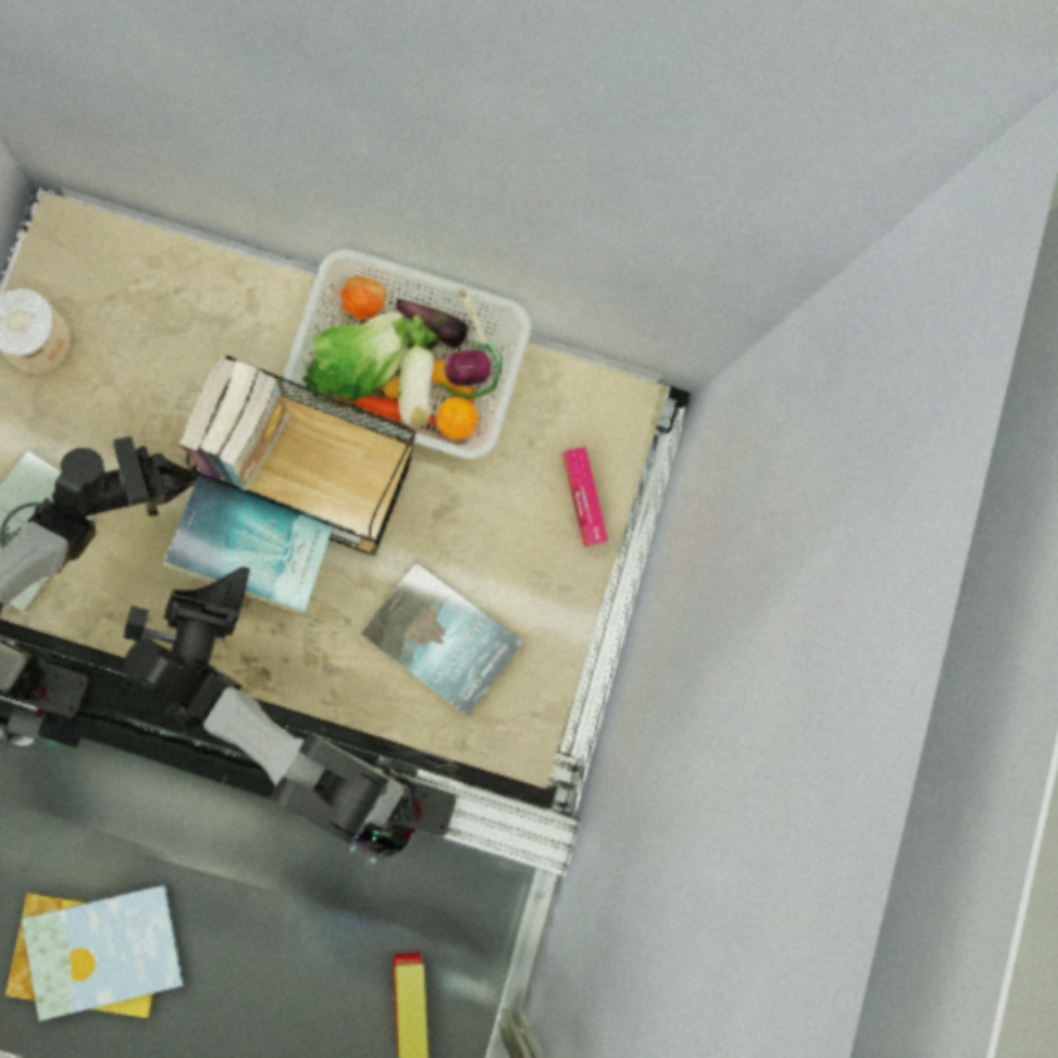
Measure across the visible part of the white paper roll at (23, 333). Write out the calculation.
Physical size ≈ 10.7 cm
Opposite edges: (4, 356), (49, 304)
Apparent size = √((49 - 4)² + (356 - 304)²) = 69 px
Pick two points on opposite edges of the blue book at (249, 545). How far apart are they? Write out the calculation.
Physical size ≈ 21.5 cm
Opposite edges: (180, 520), (317, 571)
Apparent size = √((317 - 180)² + (571 - 520)²) = 146 px
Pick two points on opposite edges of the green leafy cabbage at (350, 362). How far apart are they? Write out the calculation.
Physical size ≈ 17.6 cm
Opposite edges: (306, 373), (412, 347)
Apparent size = √((412 - 306)² + (373 - 347)²) = 109 px
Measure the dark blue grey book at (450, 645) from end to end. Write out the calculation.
Physical size ≈ 21.6 cm
Opposite edges: (387, 598), (495, 679)
Apparent size = √((495 - 387)² + (679 - 598)²) = 135 px
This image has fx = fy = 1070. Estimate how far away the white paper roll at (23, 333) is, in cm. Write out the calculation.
Distance = focal length × physical size / apparent size = 1070 × 10.7 / 69 = 165.9 cm
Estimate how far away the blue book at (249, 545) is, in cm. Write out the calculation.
Distance = focal length × physical size / apparent size = 1070 × 21.5 / 146 = 157.6 cm
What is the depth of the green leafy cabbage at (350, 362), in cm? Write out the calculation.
Distance = focal length × physical size / apparent size = 1070 × 17.6 / 109 = 172.8 cm
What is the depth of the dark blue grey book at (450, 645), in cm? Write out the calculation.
Distance = focal length × physical size / apparent size = 1070 × 21.6 / 135 = 171.2 cm
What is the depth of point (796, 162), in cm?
112.5
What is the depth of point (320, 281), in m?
1.70
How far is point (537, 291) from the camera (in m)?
1.66
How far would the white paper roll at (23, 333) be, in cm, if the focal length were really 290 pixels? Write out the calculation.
Distance = focal length × physical size / apparent size = 290 × 10.7 / 69 = 45.0 cm
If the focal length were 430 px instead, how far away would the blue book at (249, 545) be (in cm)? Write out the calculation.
Distance = focal length × physical size / apparent size = 430 × 21.5 / 146 = 63.3 cm
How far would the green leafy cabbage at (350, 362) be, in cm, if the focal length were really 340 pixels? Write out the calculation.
Distance = focal length × physical size / apparent size = 340 × 17.6 / 109 = 54.9 cm
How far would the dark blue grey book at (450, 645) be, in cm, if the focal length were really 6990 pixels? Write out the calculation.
Distance = focal length × physical size / apparent size = 6990 × 21.6 / 135 = 1118.4 cm
